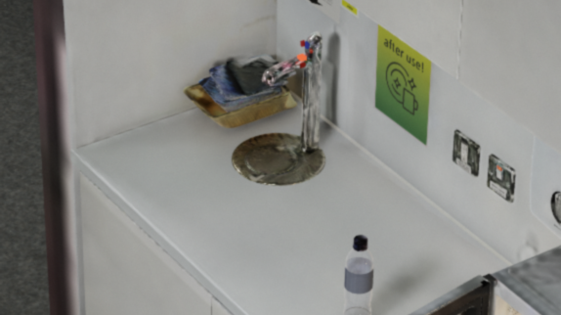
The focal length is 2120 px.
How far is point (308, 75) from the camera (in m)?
4.974
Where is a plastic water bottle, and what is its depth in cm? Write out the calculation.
Pixel: (360, 311)
Edges: (344, 289), (372, 290)
Size in pixels = sqrt((372 - 344)^2 + (290 - 289)^2) = 28 px
True size ≈ 5.9 cm
Depth = focal length * true size / size in pixels = 2120 * 5.9 / 28 = 446.7 cm
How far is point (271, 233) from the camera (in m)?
4.793
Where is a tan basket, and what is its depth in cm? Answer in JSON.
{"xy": [286, 100], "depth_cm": 517.9}
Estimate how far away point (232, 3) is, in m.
5.152
